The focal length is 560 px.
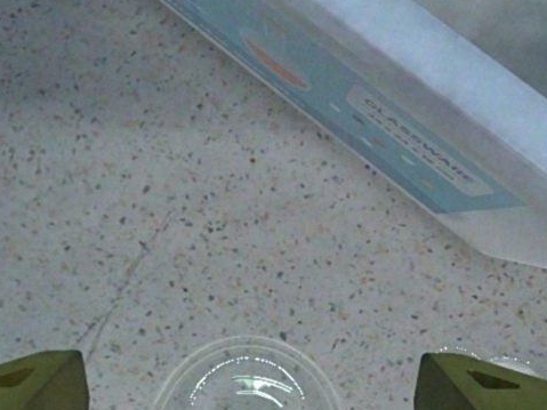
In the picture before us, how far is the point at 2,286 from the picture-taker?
268 millimetres

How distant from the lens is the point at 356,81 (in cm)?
17.3

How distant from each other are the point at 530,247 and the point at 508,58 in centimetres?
12.4

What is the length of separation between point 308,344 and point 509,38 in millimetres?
185

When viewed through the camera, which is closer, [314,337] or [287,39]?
[287,39]

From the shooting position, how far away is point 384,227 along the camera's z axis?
277 millimetres

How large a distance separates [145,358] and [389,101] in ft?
0.56

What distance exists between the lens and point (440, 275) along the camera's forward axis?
0.28 metres

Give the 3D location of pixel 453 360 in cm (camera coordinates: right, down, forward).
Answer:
(2.7, 2.3, 8.5)

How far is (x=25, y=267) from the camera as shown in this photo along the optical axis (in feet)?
0.88

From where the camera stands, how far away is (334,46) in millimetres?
160

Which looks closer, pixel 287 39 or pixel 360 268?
pixel 287 39

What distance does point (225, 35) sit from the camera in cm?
24.1

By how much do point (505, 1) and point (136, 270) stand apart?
0.759 ft

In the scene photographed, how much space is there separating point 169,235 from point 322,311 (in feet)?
0.27

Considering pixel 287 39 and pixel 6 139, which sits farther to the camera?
pixel 6 139

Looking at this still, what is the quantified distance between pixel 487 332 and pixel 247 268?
0.390 ft

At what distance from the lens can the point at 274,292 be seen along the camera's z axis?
0.27 m

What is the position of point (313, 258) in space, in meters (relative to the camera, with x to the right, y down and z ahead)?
(0.019, 0.026, 0.275)

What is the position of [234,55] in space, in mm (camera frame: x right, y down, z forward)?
(-18, -71, 263)

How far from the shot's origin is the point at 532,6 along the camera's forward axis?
0.29 metres
